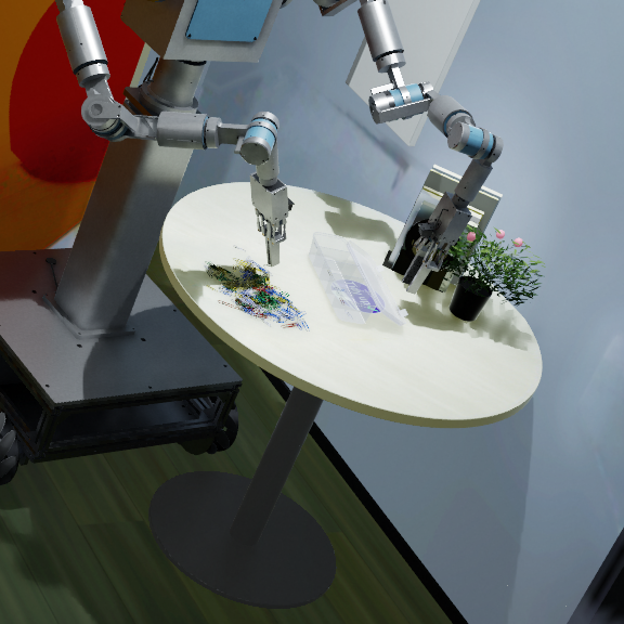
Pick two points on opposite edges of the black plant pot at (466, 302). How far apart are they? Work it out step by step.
Physical span: about 18.4 cm
Opposite edges: (467, 321), (505, 249)
Span in pixels = sqrt((505 - 467)^2 + (321 - 249)^2) = 81 px
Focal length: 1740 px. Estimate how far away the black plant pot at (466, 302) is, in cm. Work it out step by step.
Distance from the camera = focal length * physical span / span in pixels = 1740 * 18.4 / 81 = 395.3 cm
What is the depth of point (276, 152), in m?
3.525
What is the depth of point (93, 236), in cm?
404.5
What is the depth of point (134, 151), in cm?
390.3
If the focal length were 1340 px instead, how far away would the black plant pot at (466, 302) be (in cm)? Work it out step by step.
Distance from the camera = focal length * physical span / span in pixels = 1340 * 18.4 / 81 = 304.4 cm
